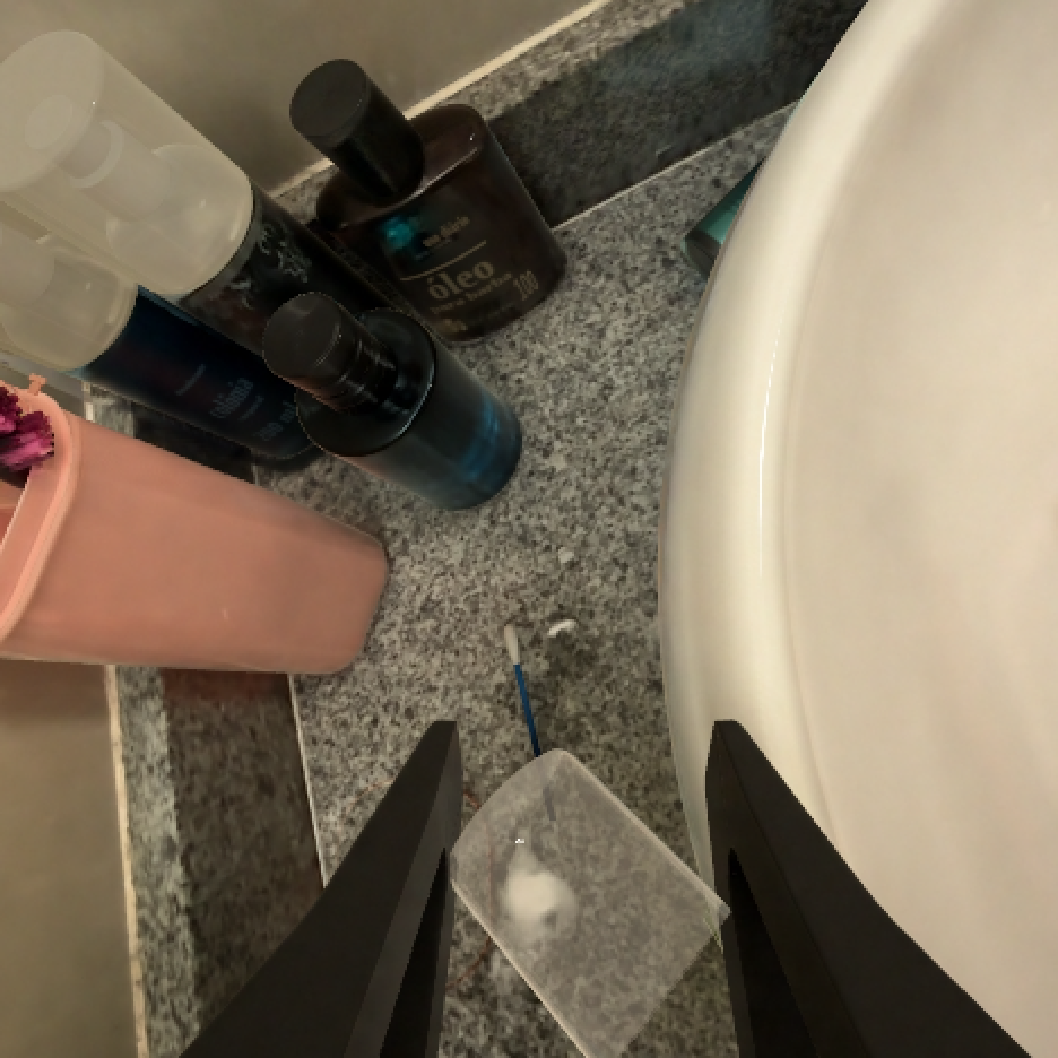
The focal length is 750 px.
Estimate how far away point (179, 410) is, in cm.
27.7
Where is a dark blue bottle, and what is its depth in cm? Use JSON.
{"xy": [405, 414], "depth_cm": 23.2}
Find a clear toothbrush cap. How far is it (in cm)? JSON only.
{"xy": [625, 909], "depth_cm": 8.4}
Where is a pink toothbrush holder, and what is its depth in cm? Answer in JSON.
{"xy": [57, 588], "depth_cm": 18.0}
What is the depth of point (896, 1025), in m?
0.055
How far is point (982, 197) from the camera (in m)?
0.174
